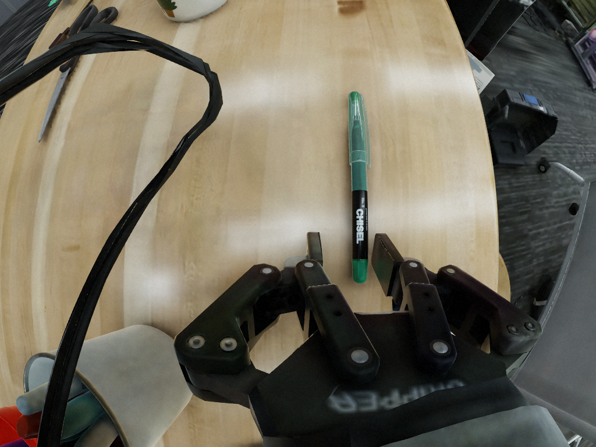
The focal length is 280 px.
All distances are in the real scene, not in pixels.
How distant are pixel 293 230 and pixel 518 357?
0.475ft

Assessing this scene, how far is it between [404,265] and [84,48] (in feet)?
0.603

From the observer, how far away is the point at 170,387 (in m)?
0.124

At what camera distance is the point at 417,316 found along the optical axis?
8.3 centimetres

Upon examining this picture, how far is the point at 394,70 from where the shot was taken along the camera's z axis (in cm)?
19.4

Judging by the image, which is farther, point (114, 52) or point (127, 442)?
point (114, 52)

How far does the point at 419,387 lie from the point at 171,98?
242 millimetres

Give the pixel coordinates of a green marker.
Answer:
[358,235]

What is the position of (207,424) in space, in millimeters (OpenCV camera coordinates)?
(-68, 150, 161)

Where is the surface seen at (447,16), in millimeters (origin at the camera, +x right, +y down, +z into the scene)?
(160, -221, 204)

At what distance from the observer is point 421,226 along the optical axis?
0.581ft

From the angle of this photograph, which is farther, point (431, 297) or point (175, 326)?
point (175, 326)

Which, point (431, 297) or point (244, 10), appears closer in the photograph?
point (431, 297)

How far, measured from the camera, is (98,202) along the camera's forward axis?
7.29 inches

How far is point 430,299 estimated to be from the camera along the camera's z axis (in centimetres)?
9.0

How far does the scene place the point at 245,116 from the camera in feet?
0.624

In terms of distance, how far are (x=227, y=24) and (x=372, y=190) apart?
0.202 meters

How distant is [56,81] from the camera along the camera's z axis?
208mm
